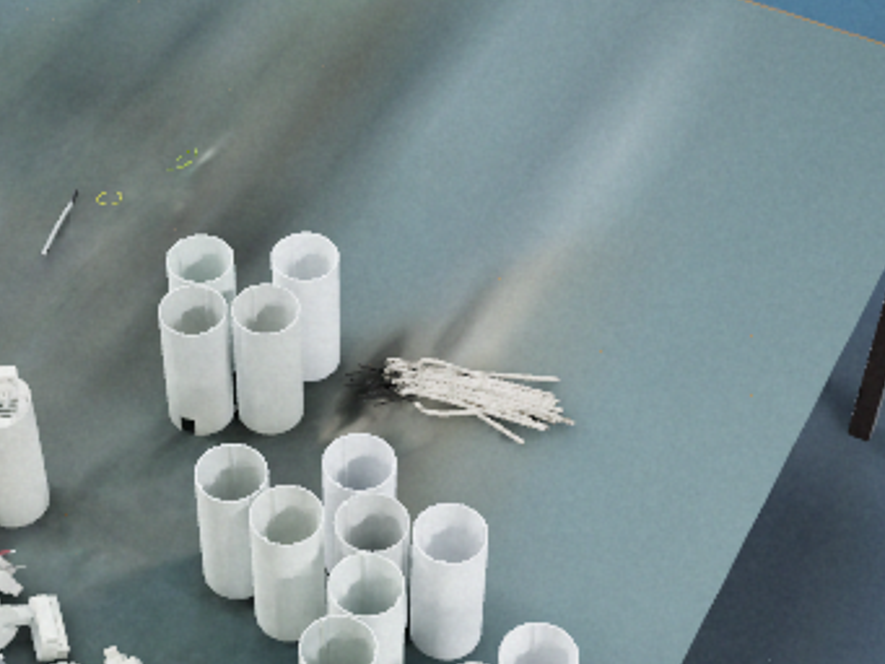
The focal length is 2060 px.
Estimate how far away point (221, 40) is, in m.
3.15
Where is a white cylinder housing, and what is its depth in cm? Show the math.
Location: (263, 341)
Endpoints: (236, 360), (300, 358)
Apparent span = √((300 - 236)² + (360 - 358)²) = 64 px
Real span ≈ 8.0 cm
Distance from the camera = focal length · real span / apparent span = 2060 · 8.0 / 64 = 257.5 cm
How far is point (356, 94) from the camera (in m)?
3.06
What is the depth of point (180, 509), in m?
2.55
